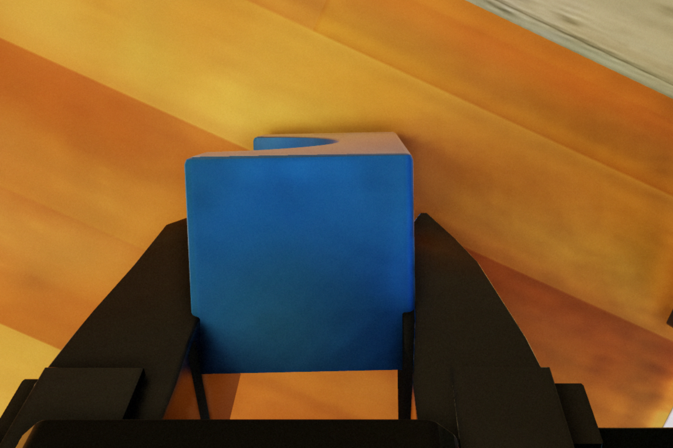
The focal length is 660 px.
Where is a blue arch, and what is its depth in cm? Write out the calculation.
Pixel: (263, 298)
Edges: (188, 255), (414, 250)
Apparent span = √((414 − 188)² + (255 − 250)²) = 226 px
Physical span ≈ 2.9 cm
Depth = focal length × physical span ÷ apparent span = 660 × 2.9 ÷ 226 = 8.5 cm
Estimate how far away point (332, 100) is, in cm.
14.4
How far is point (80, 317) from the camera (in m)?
0.149
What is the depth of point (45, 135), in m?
0.145
